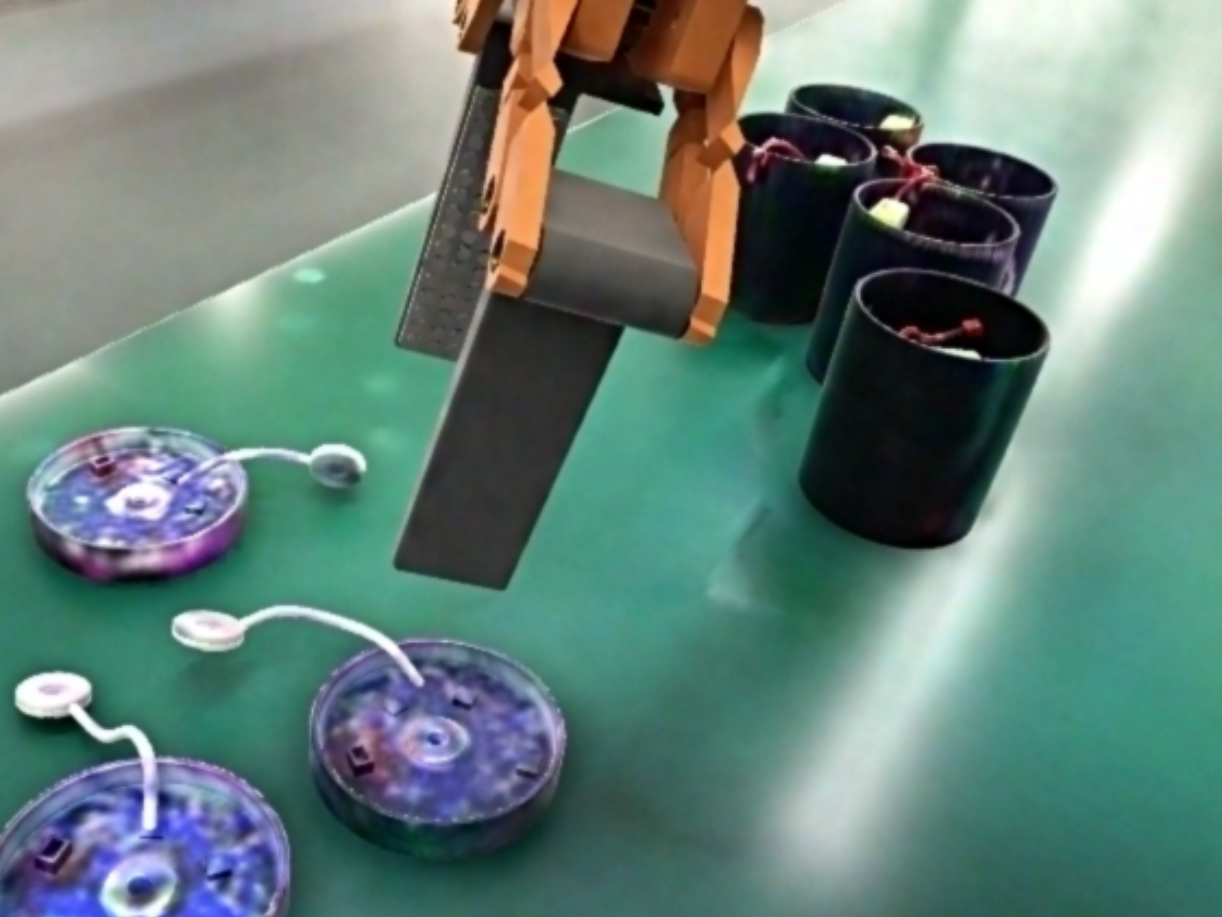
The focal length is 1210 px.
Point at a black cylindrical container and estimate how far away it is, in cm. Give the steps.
Pixel: (885, 441)
Opposite edges: (877, 541), (965, 278)
Span in pixels = √((965 - 877)² + (541 - 278)²) = 277 px
Real span ≈ 9.3 cm
Distance = focal length · real span / span in pixels = 1210 · 9.3 / 277 = 40.6 cm
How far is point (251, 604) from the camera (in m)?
0.33
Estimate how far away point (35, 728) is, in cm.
29.0
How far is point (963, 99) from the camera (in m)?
0.83
